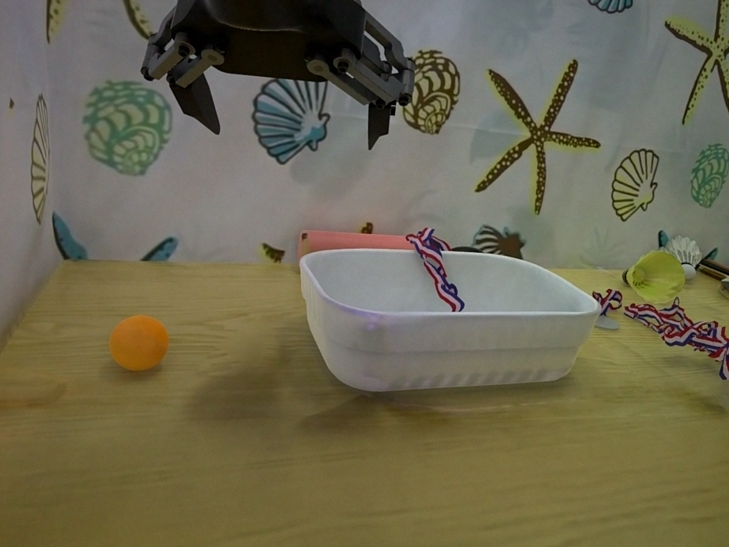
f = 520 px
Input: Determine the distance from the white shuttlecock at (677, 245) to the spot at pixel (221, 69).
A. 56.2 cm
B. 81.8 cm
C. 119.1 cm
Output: B
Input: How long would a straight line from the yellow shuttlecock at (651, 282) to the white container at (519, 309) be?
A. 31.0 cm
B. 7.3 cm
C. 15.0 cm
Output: A
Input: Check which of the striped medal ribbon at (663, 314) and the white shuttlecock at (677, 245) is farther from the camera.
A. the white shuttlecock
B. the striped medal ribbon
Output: A
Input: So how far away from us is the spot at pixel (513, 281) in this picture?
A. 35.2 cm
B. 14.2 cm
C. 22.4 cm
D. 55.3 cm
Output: D
